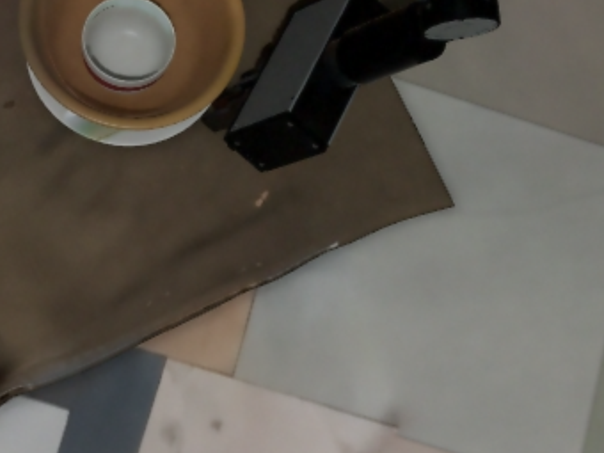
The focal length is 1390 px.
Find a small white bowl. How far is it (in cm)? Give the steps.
Location: (134, 50)
Edges: (82, 44), (175, 44)
Apparent size = 175 - 82 = 93 px
Physical size ≈ 8.0 cm
Distance = focal length · physical size / apparent size = 1390 · 8.0 / 93 = 119.6 cm
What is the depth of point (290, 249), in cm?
118.5
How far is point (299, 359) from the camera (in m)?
1.176
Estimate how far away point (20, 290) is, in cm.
114.3
